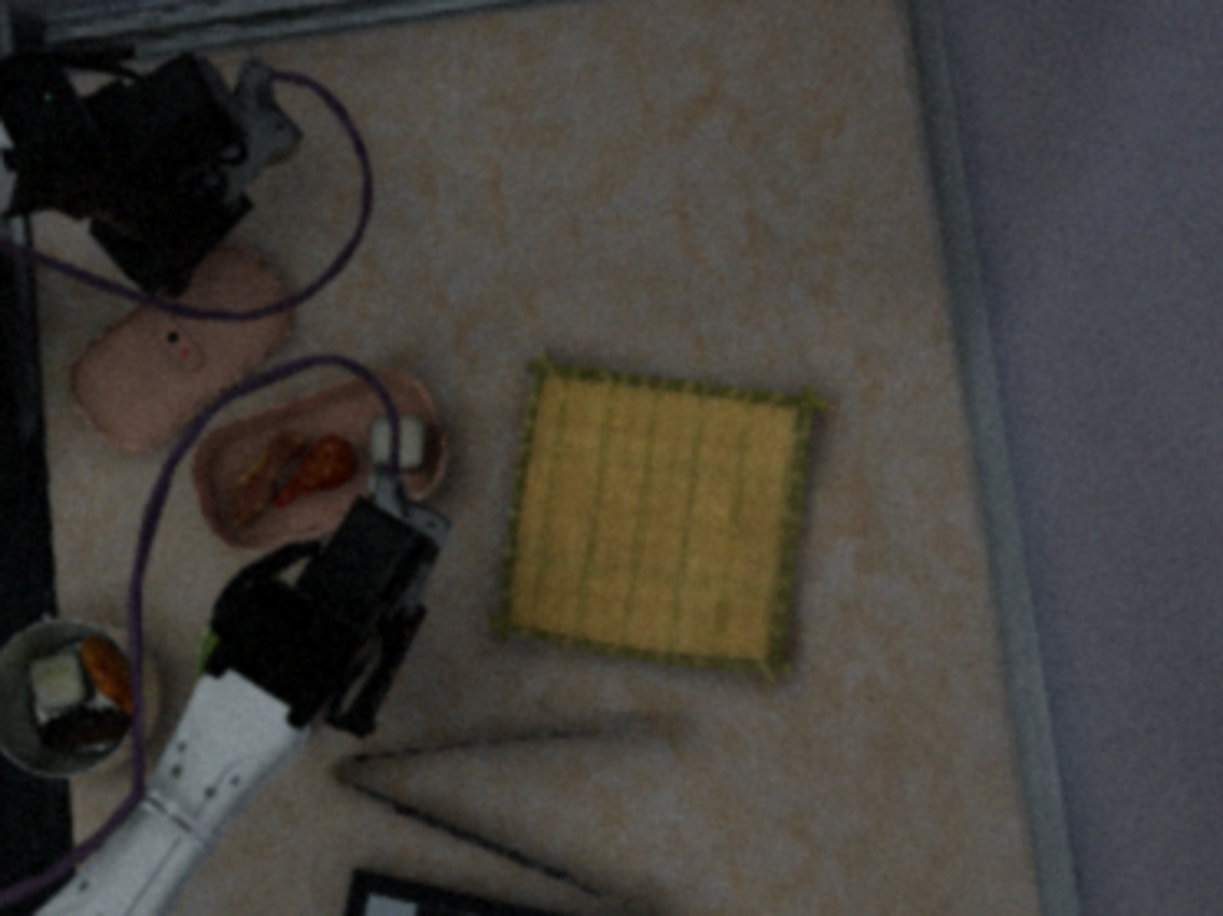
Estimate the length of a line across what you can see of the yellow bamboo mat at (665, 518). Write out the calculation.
Real size ≈ 21.4 cm
Endpoints: (511, 499), (797, 536)
Size in the image = √((797 - 511)² + (536 - 499)²) = 288 px
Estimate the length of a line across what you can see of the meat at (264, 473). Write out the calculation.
Real size ≈ 7.9 cm
Endpoints: (234, 514), (296, 431)
Size in the image = √((296 - 234)² + (514 - 431)²) = 104 px
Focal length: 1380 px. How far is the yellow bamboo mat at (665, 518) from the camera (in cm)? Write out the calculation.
Distance = focal length × real size / size in the image = 1380 × 21.4 / 288 = 102.5 cm
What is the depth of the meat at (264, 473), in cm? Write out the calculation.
Distance = focal length × real size / size in the image = 1380 × 7.9 / 104 = 104.8 cm
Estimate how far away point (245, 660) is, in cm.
72.9
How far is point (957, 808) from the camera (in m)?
1.00
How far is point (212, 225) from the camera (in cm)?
96.2
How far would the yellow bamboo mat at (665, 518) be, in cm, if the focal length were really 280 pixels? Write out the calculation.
Distance = focal length × real size / size in the image = 280 × 21.4 / 288 = 20.8 cm
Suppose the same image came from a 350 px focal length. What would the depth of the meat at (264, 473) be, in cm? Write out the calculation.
Distance = focal length × real size / size in the image = 350 × 7.9 / 104 = 26.6 cm
